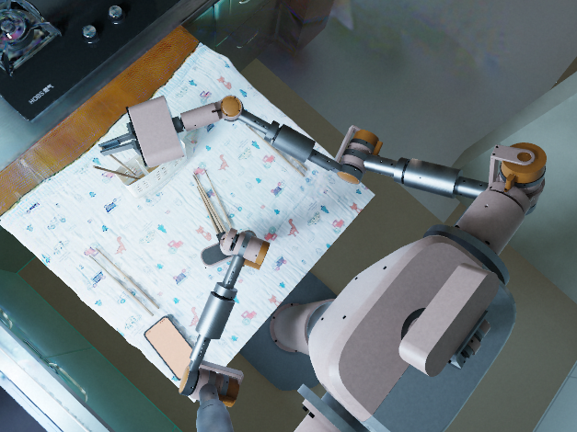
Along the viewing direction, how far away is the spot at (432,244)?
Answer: 0.76 m
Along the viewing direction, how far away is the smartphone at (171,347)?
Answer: 1.26 m
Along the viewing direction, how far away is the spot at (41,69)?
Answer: 1.40 m
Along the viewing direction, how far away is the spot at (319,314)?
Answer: 1.22 m
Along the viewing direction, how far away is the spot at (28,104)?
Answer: 1.37 m
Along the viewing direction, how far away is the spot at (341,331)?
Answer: 0.73 m
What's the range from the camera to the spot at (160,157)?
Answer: 1.01 m
